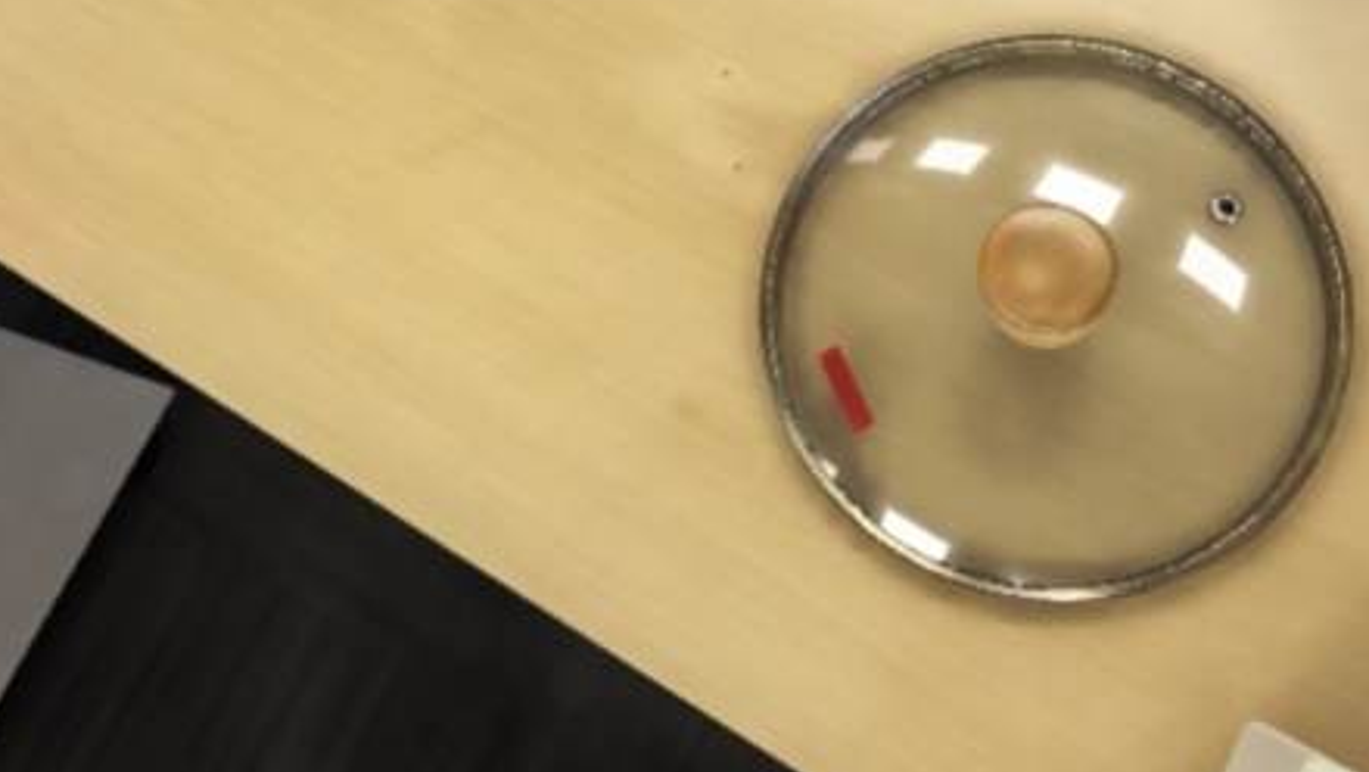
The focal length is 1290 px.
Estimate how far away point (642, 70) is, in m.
0.433
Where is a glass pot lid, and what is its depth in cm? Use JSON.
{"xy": [1112, 415], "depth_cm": 34.9}
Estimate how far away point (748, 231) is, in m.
0.408
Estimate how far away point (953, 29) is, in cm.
41.3
